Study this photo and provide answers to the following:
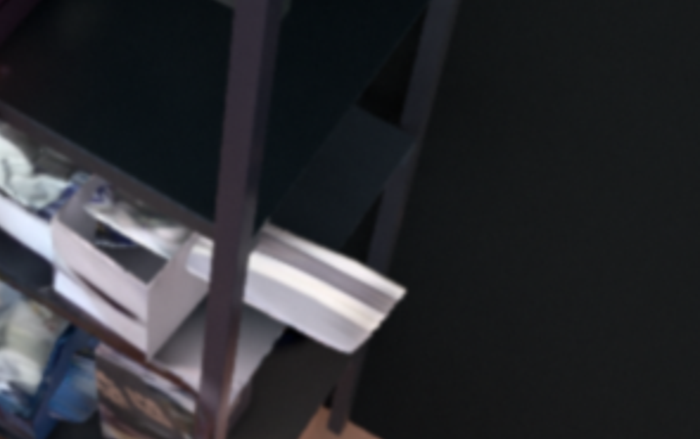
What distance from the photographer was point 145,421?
6.469 ft

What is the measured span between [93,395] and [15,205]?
50.0cm

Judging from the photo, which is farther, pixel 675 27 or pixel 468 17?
pixel 468 17

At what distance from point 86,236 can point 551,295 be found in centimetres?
62.6

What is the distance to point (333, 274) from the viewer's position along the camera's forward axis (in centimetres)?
163.3

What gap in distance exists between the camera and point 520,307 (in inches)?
79.93

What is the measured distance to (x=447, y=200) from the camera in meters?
1.94

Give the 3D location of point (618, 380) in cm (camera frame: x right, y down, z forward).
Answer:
(33.6, 20.3, 203.9)

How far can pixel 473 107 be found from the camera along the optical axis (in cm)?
179.2

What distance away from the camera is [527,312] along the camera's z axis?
6.660 feet

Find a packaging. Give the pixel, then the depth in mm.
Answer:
(312, 274), 1616 mm

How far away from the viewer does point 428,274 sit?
6.835 feet

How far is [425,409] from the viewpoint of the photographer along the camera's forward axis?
2.35 m

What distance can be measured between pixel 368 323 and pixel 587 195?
0.31 m

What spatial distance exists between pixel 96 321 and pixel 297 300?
210mm

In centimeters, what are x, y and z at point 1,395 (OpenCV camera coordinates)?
(-43.5, 21.9, 197.6)
